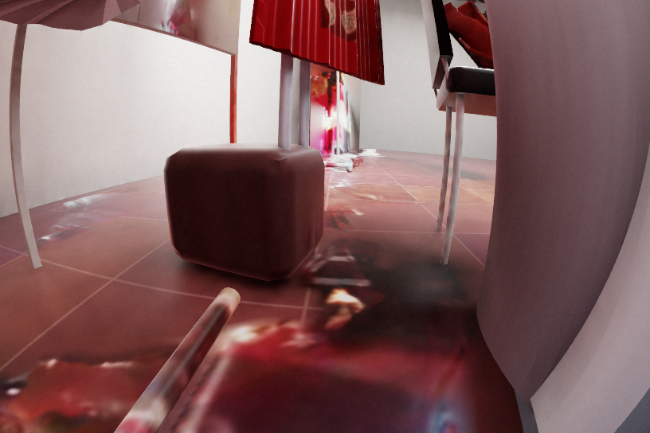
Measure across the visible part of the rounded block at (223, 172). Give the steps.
Actual span ≈ 32.9 cm
Edge pixels: (164, 178), (324, 162)
Span in the image = √((324 − 164)² + (178 − 162)²) = 161 px
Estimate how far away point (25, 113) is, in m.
0.864
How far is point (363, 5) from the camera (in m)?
0.583
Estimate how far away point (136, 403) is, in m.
0.172
